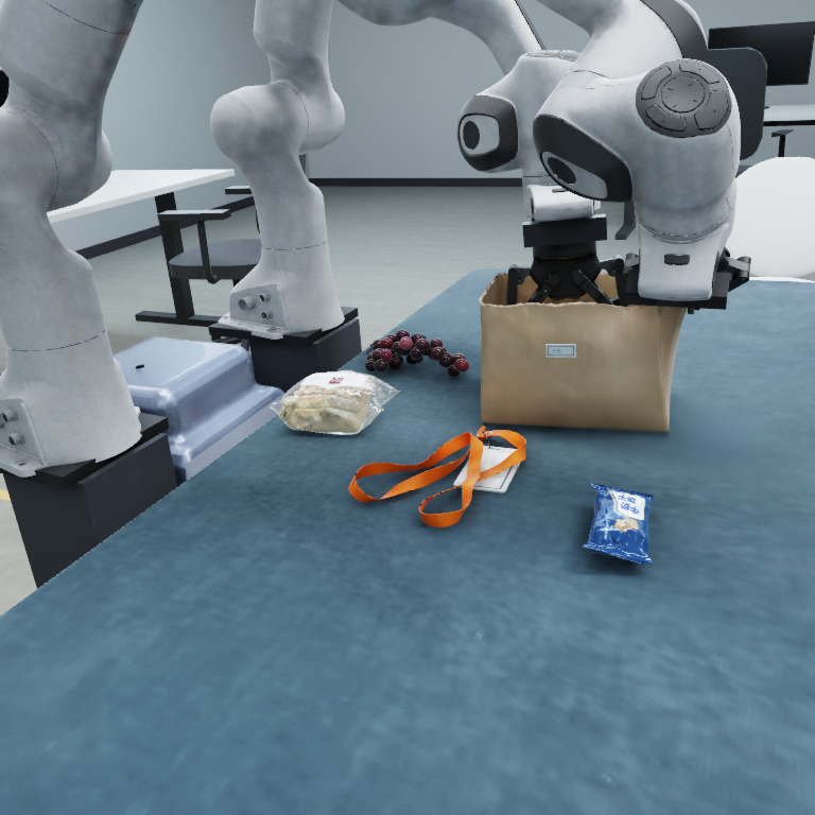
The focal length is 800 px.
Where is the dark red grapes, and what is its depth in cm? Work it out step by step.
Position in the image: (386, 348)
Edge pixels: (369, 349), (464, 356)
Span in the image = sqrt((464 - 369)^2 + (356 - 349)^2) = 95 px
Actual span ≈ 14.3 cm
Depth = focal length * actual span / span in the image = 800 * 14.3 / 95 = 120.4 cm
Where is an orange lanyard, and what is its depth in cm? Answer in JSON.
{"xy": [514, 436], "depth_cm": 92.1}
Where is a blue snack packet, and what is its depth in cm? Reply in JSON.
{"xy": [626, 515], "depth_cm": 72.2}
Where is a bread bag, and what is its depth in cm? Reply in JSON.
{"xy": [310, 399], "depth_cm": 97.2}
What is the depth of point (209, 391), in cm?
115.1
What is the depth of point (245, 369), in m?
1.23
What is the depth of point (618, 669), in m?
0.59
